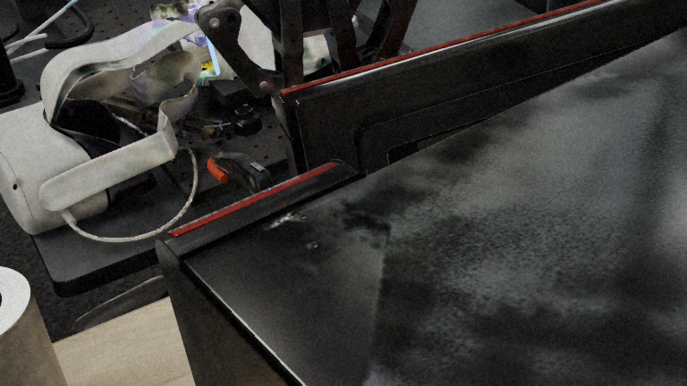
<question>How far is the white equipment located at x=55, y=163 from me, looking through this camera in inches? Number only.</question>
<answer>42.1</answer>
<question>I'd like to know how much farther the spot at pixel x=400, y=29 is than the spot at pixel x=546, y=227 from where the camera is. Answer in inches. Number only.</question>
<answer>7.1</answer>
<question>How far is the spot at pixel x=95, y=3 from me, looking through this camera in inches? Number only.</question>
<answer>59.9</answer>
<question>Report the depth value at the spot at pixel x=73, y=343. Answer in inches. Number only.</question>
<answer>38.8</answer>
<question>What's the distance from my viewpoint to the spot at pixel x=2, y=18 in inches? Number only.</question>
<answer>61.5</answer>
<question>How far is the white equipment located at x=55, y=163 located from the spot at pixel x=400, y=29 in inches? Number only.</question>
<answer>18.6</answer>
<question>In this picture, how far from the camera is the spot at pixel x=210, y=67 in inches? Number only.</question>
<answer>48.3</answer>
<question>Quick one: depth of the spot at pixel x=289, y=39 in inches? Number only.</question>
<answer>27.0</answer>
